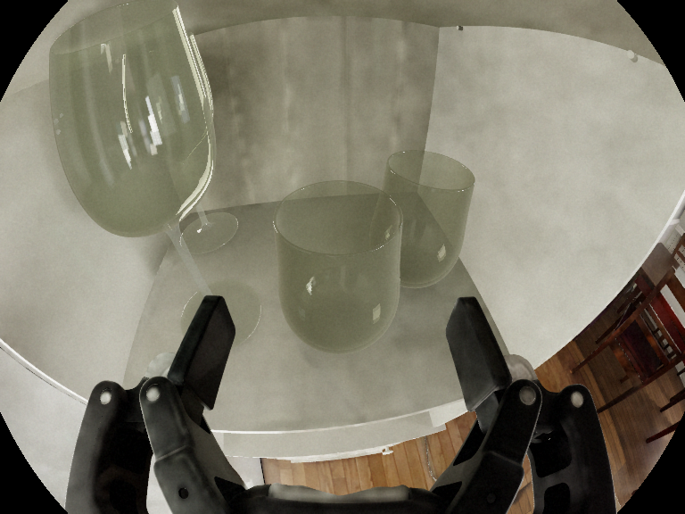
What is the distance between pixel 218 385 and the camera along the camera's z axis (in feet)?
0.251

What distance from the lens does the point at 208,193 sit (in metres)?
0.316

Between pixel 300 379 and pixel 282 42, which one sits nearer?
pixel 300 379

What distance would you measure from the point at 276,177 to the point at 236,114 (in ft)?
0.320

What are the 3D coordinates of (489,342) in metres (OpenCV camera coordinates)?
(0.046, 0.026, 0.068)

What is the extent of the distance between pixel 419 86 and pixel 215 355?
0.326 meters

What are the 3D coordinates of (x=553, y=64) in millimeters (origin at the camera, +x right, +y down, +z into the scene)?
(136, -124, 93)

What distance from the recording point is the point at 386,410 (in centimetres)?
15.8

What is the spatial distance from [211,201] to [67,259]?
22.7cm

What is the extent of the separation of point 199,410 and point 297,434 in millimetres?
362

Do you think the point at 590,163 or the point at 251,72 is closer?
the point at 590,163

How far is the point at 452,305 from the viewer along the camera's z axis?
222mm

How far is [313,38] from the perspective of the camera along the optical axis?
20.4 cm

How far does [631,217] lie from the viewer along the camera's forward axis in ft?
0.233

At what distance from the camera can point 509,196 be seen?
175 mm

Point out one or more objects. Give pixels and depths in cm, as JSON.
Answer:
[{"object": "chair", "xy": [626, 325], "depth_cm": 73.1}, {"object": "wine glass", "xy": [102, 95], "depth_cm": 5.2}, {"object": "stemless glass", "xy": [343, 231], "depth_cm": 19.2}]

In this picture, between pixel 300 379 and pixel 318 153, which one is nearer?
pixel 300 379

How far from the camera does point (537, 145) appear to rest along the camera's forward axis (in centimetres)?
13.4
